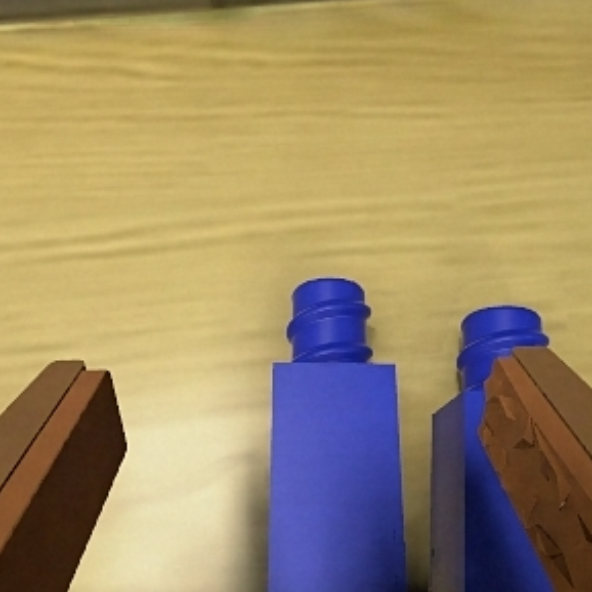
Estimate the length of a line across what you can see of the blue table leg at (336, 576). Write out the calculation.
Real span ~ 2.9 cm
Edge pixels: (268, 576), (405, 576)
Apparent span = 405 - 268 = 137 px
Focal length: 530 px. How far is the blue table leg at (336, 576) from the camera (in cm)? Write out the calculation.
Depth = focal length * real span / apparent span = 530 * 2.9 / 137 = 11.2 cm
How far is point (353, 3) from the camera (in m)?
0.201
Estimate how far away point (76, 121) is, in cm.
18.5
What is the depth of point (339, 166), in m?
0.179
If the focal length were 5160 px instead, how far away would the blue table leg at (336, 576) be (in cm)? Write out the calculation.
Depth = focal length * real span / apparent span = 5160 * 2.9 / 137 = 109.2 cm
